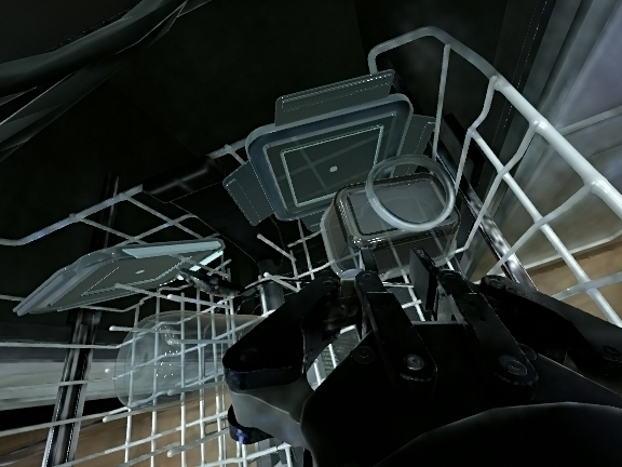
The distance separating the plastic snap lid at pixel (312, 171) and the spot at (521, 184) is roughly 21.6 cm.
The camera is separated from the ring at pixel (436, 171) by 26.5 cm.
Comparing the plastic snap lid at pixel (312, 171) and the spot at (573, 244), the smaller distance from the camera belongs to the plastic snap lid at pixel (312, 171).
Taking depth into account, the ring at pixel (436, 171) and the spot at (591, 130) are 12.5 cm apart.
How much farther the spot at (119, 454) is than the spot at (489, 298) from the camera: 90.2 cm.
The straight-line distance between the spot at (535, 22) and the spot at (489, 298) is 17.3 cm.
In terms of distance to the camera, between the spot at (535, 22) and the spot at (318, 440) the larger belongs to the spot at (535, 22).
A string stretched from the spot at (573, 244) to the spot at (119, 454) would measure 150.9 cm.
